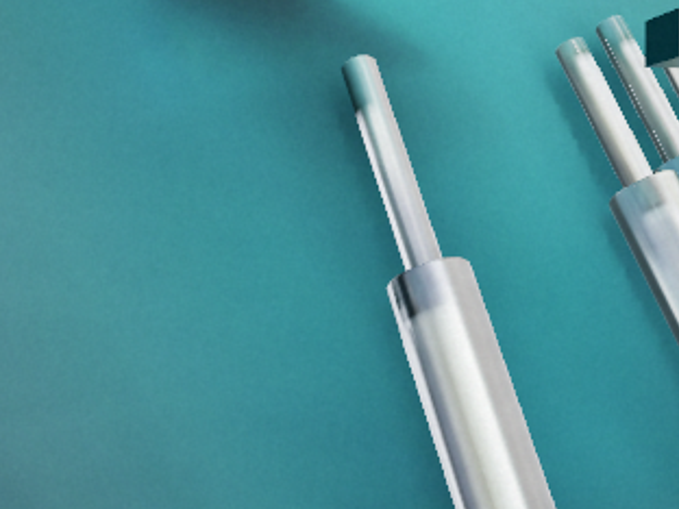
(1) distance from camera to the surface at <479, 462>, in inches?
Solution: 5.6 inches
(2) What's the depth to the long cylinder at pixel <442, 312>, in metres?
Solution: 0.149 metres
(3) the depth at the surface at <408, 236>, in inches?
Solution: 6.2 inches
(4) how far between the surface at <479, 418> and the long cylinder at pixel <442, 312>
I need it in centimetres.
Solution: 1.9 centimetres
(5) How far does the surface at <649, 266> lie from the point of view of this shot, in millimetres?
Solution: 182 millimetres
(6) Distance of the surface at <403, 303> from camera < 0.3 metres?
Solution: yes
